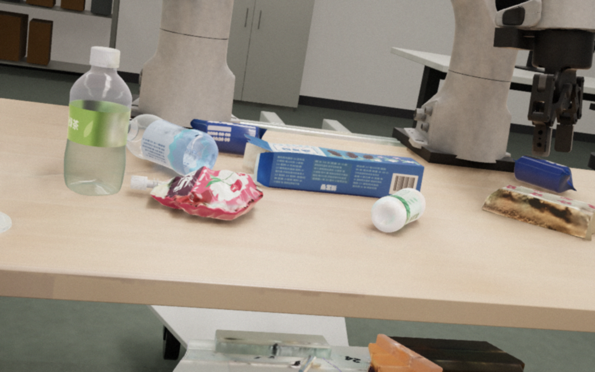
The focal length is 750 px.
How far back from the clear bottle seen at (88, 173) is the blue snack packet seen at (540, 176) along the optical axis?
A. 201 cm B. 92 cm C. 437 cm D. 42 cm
D
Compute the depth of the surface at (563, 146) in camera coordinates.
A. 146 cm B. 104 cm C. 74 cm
B
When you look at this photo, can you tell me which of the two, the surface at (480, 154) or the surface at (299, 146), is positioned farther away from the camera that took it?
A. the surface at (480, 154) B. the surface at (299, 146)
A
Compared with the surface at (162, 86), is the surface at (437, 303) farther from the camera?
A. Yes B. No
B
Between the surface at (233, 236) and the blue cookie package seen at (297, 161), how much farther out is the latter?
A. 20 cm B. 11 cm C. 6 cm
A
